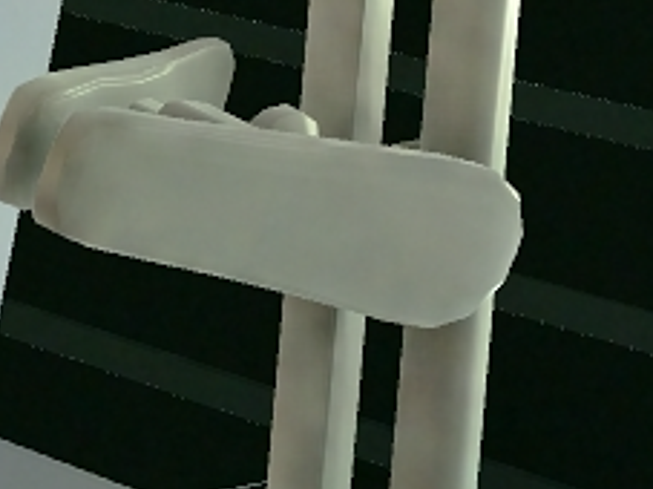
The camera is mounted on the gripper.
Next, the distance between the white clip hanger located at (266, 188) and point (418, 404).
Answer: 4.5 centimetres
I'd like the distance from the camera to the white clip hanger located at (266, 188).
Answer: 15.0 centimetres
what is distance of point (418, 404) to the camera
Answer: 18.8 centimetres
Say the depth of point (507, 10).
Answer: 18.8 centimetres
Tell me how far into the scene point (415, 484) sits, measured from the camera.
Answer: 18.8 centimetres
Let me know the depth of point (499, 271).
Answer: 17.5 centimetres
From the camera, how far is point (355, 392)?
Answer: 19.9 centimetres
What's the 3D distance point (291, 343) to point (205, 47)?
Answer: 3.4 centimetres
